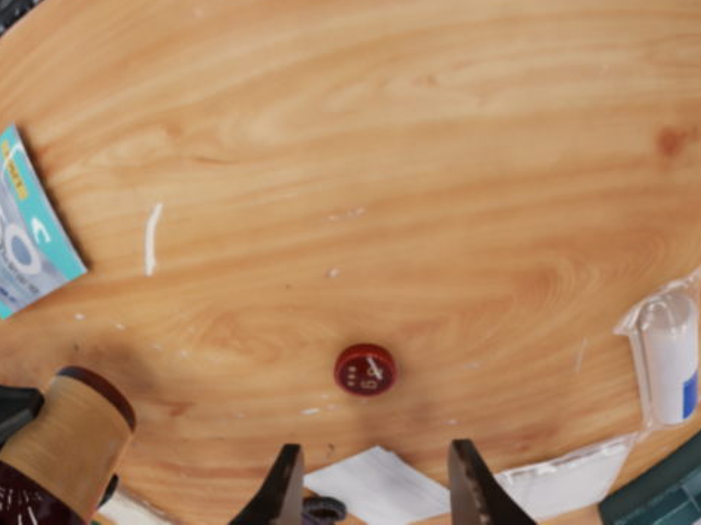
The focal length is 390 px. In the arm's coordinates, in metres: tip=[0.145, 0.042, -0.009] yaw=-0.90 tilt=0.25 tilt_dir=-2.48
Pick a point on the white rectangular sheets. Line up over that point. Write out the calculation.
White rectangular sheets: pixel (374, 485)
Where the gripper would land: (375, 393)
Offset right in the picture ≈ 0.000 m
Offset up in the picture ≈ -0.089 m
Picture right, in the arm's axes = (cos(yaw), sin(yaw)) = (cos(-0.90), sin(-0.90)) = (0.622, -0.783)
Picture up, in the arm's axes = (-sin(yaw), cos(yaw)) = (0.783, 0.622)
Move = offset right · picture right + offset up · picture up = 0.000 · (0.622, -0.783) + (-0.089) · (0.783, 0.622) = (-0.070, -0.055) m
New position = tip + move = (0.145, 0.042) + (-0.070, -0.055) = (0.075, -0.013) m
Length of the move = √((-0.070)² + (-0.055)²) = 0.089 m
Already lined up (within 0.02 m)? 0.089 ≥ 0.02, so no
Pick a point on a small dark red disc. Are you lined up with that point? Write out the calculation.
Small dark red disc: pixel (363, 369)
Where the gripper would land: (375, 393)
Offset right in the picture ≈ -0.005 m
Offset up in the picture ≈ 0.016 m
Picture right, in the arm's axes = (cos(yaw), sin(yaw)) = (cos(-0.90), sin(-0.90)) = (0.622, -0.783)
Picture up, in the arm's axes = (-sin(yaw), cos(yaw)) = (0.783, 0.622)
Move = offset right · picture right + offset up · picture up = -0.005 · (0.622, -0.783) + 0.016 · (0.783, 0.622) = (0.009, 0.014) m
New position = tip + move = (0.145, 0.042) + (0.009, 0.014) = (0.154, 0.056) m
Length of the move = √(0.009² + 0.014²) = 0.017 m
Lined up (within 0.02 m)? 0.017 < 0.02, so yes
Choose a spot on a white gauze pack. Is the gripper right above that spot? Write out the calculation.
White gauze pack: pixel (595, 474)
Where the gripper would land: (375, 393)
Offset right in the picture ≈ 0.145 m
Offset up in the picture ≈ -0.095 m
Picture right, in the arm's axes = (cos(yaw), sin(yaw)) = (cos(-0.90), sin(-0.90)) = (0.622, -0.783)
Picture up, in the arm's axes = (-sin(yaw), cos(yaw)) = (0.783, 0.622)
Move = offset right · picture right + offset up · picture up = 0.145 · (0.622, -0.783) + (-0.095) · (0.783, 0.622) = (0.016, -0.173) m
New position = tip + move = (0.145, 0.042) + (0.016, -0.173) = (0.161, -0.131) m
Length of the move = √(0.016² + (-0.173)²) = 0.174 m
Lined up (within 0.02 m)? 0.174 ≥ 0.02, so no
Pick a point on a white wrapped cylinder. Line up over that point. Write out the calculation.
White wrapped cylinder: pixel (654, 348)
Where the gripper would land: (375, 393)
Offset right in the picture ≈ 0.122 m
Offset up in the picture ≈ 0.027 m
Picture right, in the arm's axes = (cos(yaw), sin(yaw)) = (cos(-0.90), sin(-0.90)) = (0.622, -0.783)
Picture up, in the arm's axes = (-sin(yaw), cos(yaw)) = (0.783, 0.622)
Move = offset right · picture right + offset up · picture up = 0.122 · (0.622, -0.783) + 0.027 · (0.783, 0.622) = (0.097, -0.079) m
New position = tip + move = (0.145, 0.042) + (0.097, -0.079) = (0.242, -0.037) m
Length of the move = √(0.097² + (-0.079)²) = 0.125 m
Already lined up (within 0.02 m)? 0.125 ≥ 0.02, so no
